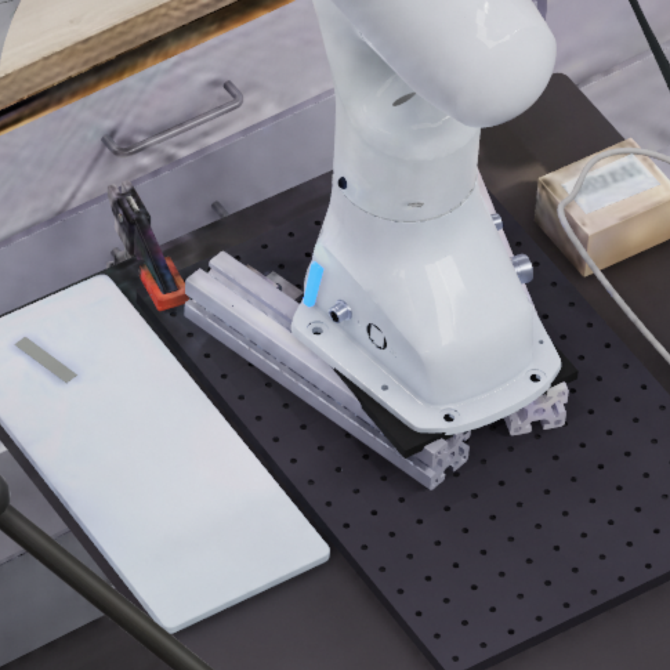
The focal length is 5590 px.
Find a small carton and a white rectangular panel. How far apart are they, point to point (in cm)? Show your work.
Small carton: pixel (622, 214), depth ≈ 447.7 cm
White rectangular panel: pixel (136, 430), depth ≈ 436.3 cm
Difference in the image plane ≈ 42.2 cm
Depth difference = 447.7 − 436.3 = 11.4 cm
Straight-line distance = √(difference in the image plane² + depth difference²) = √(42.2² + 11.4²) = 43.7 cm
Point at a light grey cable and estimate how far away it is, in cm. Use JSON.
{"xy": [593, 265], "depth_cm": 444.8}
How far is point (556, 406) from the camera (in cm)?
437.2
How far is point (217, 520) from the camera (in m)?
4.31
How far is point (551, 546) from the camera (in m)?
4.30
